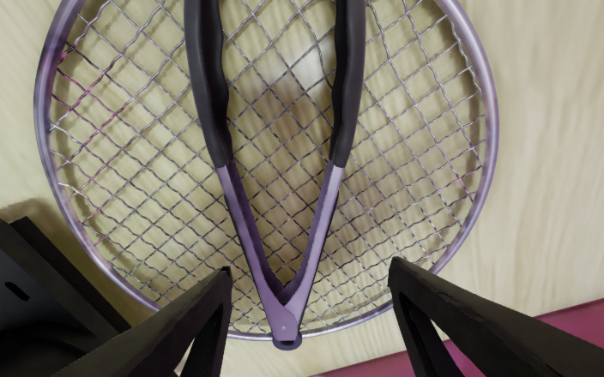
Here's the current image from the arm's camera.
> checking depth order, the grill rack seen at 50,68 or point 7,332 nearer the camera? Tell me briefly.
The grill rack seen at 50,68 is closest.
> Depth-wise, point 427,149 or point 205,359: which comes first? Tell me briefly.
It looks like point 205,359 is nearer.
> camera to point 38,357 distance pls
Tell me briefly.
Looks like 118 mm.
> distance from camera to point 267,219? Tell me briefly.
Point 267,219 sits about 150 mm away.
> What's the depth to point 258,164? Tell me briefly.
I'd estimate 135 mm.
